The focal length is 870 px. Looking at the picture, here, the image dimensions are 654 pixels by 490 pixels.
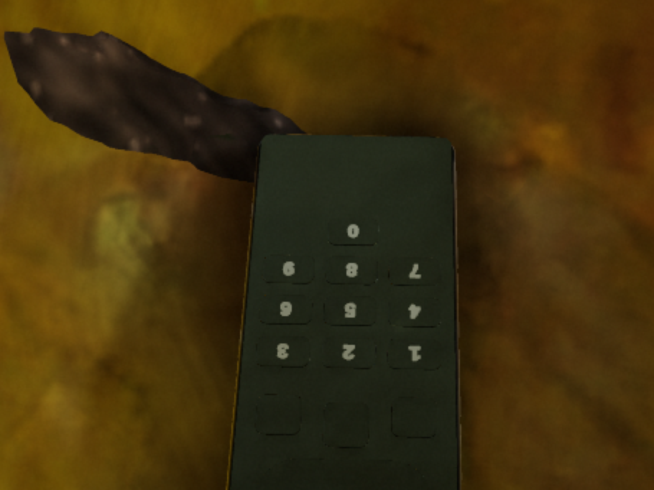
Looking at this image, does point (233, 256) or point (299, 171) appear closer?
point (299, 171)

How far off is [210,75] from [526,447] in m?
0.116

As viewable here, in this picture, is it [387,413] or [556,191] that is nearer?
[387,413]

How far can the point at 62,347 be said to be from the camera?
0.206 m

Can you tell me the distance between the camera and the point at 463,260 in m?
0.214

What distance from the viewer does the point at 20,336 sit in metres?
0.202

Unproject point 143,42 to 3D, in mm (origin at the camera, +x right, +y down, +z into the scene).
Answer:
(-41, -45, 197)

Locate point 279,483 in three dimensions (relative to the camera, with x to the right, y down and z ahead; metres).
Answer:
(-0.009, 0.045, 0.165)

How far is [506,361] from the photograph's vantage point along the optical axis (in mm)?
210

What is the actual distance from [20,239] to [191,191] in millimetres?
40

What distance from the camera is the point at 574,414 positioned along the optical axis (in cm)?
20.2

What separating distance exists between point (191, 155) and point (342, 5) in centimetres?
5.1

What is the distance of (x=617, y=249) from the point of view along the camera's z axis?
7.78 inches

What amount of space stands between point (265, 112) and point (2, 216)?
64 mm

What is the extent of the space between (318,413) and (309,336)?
0.016m

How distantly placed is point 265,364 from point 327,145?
0.053 metres

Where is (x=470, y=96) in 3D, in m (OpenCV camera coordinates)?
(0.034, -0.035, 0.203)

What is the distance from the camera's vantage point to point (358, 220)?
18.8cm

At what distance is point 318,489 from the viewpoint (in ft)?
0.538

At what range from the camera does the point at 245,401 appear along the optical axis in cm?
17.2

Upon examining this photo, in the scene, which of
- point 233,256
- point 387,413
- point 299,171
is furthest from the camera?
point 233,256

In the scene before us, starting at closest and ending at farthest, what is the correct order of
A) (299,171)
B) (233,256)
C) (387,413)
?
1. (387,413)
2. (299,171)
3. (233,256)
